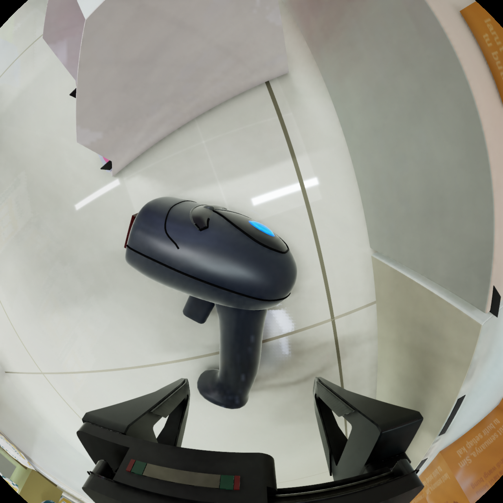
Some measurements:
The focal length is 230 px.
What lateral correction lines the TCP up with the spot at 235,364?
Left by 1.2 centimeters.

If we only count the gripper's forward direction, how far is the spot at 231,320 from the fingertips?
Approx. 0.8 centimeters.

Along the gripper frame's vertical axis, how far is the spot at 231,320 from where the gripper points?
Up by 4.8 centimeters.

My fingers vs the spot at 231,320: how far apart, left to right?
Left by 1.3 centimeters.

